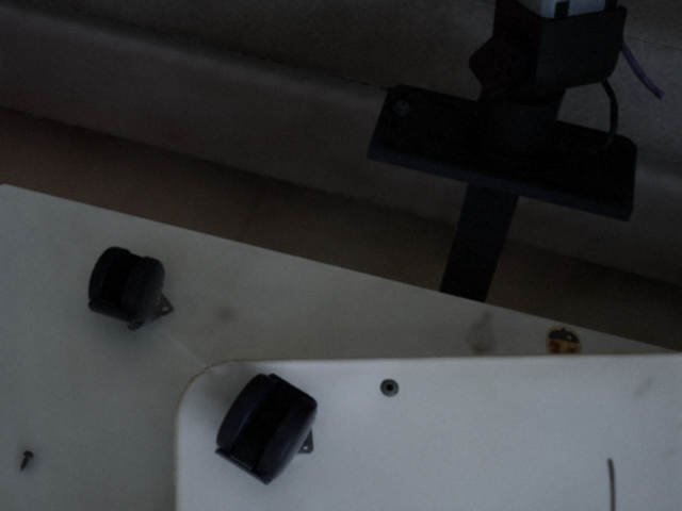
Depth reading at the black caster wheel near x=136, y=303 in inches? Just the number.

25.0

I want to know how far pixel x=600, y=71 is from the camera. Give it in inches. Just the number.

27.9

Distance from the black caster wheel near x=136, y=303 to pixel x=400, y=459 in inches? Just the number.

8.0

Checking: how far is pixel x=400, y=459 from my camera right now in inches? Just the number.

21.0

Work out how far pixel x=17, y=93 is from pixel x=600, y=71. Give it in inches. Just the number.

29.4

